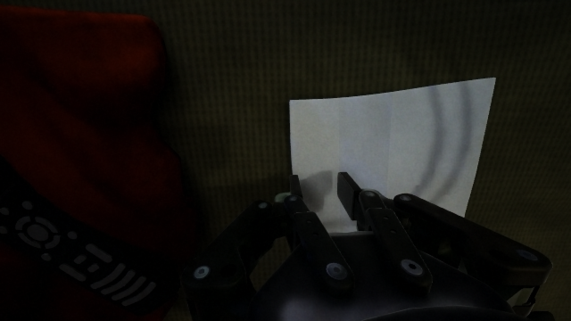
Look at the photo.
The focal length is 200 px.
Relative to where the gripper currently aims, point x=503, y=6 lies 132 mm to the right and 132 mm up.
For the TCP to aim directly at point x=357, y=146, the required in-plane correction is 34 mm to the right and 29 mm up.
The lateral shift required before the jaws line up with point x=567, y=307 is 357 mm to the right.
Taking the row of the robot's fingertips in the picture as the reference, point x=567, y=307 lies below it.
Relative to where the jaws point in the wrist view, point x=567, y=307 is 204 mm down.
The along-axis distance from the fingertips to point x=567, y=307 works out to 29 mm.
